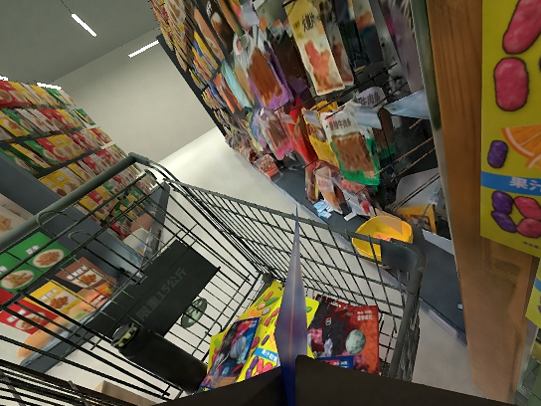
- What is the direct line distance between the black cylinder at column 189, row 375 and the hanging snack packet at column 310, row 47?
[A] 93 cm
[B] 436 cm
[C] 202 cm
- A
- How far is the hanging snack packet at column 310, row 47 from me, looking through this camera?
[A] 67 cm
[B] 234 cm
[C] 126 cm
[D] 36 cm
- A
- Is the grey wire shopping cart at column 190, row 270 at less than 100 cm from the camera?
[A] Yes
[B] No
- A
